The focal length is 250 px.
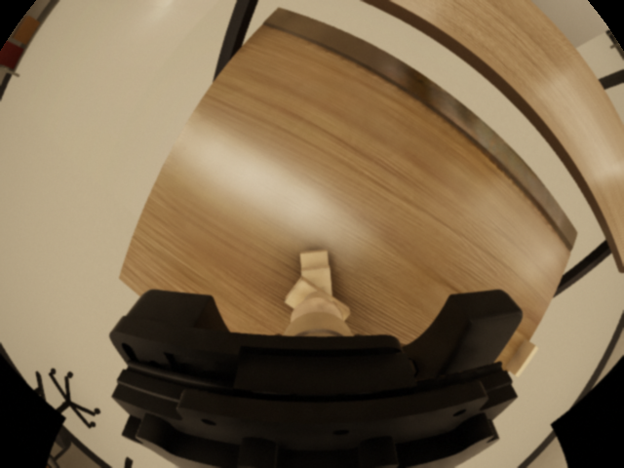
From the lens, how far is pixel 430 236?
275 millimetres

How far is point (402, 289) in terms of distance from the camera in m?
0.281

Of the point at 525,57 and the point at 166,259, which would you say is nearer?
the point at 525,57

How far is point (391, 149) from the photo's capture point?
0.267 m

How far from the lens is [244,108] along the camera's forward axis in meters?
0.263

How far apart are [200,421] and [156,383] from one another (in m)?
0.013

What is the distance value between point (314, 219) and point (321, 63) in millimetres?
195

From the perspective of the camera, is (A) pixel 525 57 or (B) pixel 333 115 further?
(B) pixel 333 115

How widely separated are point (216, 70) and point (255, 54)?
0.059 metres

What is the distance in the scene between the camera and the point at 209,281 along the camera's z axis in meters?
0.281

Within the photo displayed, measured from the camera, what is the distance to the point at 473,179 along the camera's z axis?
0.883 feet

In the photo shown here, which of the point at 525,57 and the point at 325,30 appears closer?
the point at 525,57

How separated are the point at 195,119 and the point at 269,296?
23.7 centimetres

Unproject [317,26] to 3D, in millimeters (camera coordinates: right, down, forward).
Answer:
(7, -276, 252)

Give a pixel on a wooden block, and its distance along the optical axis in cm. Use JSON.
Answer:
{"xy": [526, 349], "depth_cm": 27.5}

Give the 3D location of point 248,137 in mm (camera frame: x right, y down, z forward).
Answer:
(-74, -111, 266)

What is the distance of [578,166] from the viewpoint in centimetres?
13.6

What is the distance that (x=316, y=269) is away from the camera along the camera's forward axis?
0.249m
